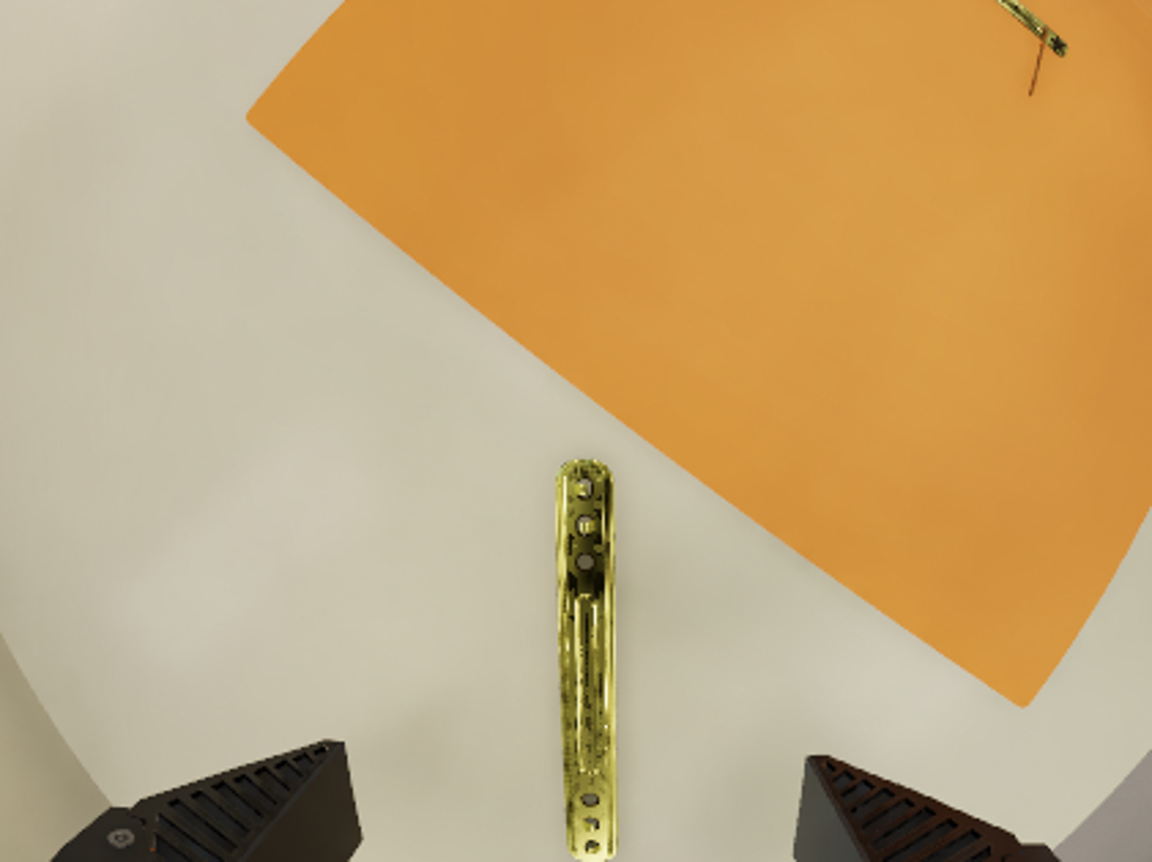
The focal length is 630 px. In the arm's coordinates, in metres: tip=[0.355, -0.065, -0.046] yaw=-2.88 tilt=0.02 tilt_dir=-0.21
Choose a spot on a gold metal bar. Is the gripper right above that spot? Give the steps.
Gold metal bar: at (595, 617)
Where the gripper would land: (589, 687)
Error right in the image ≈ 0.002 m
Error up in the image ≈ 0.022 m
Image right, in the arm's axes = (cos(yaw), sin(yaw)) = (cos(-2.88), sin(-2.88)) = (-0.966, -0.259)
Image up, in the arm's axes = (-sin(yaw), cos(yaw)) = (0.259, -0.966)
Move = error right × image right + error up × image up = 0.002 × (-0.966, -0.259) + 0.022 × (0.259, -0.966) = (0.004, -0.022) m
Target = tip + move = (0.355, -0.065) + (0.004, -0.022) = (0.359, -0.087) m
Distance to move = √(0.004² + (-0.022)²) = 0.022 m
Lined up (within 0.02 m)? 0.022 ≥ 0.02, so no
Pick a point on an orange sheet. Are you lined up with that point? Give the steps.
Orange sheet: at (920, 116)
Where the gripper would land: (589, 687)
Error right in the image ≈ 0.106 m
Error up in the image ≈ 0.175 m
Image right, in the arm's axes = (cos(yaw), sin(yaw)) = (cos(-2.88), sin(-2.88)) = (-0.966, -0.259)
Image up, in the arm's axes = (-sin(yaw), cos(yaw)) = (0.259, -0.966)
Move = error right × image right + error up × image up = 0.106 × (-0.966, -0.259) + 0.175 × (0.259, -0.966) = (-0.057, -0.197) m
Target = tip + move = (0.355, -0.065) + (-0.057, -0.197) = (0.298, -0.262) m
Distance to move = √((-0.057)² + (-0.197)²) = 0.205 m
Lined up (within 0.02 m)? 0.205 ≥ 0.02, so no
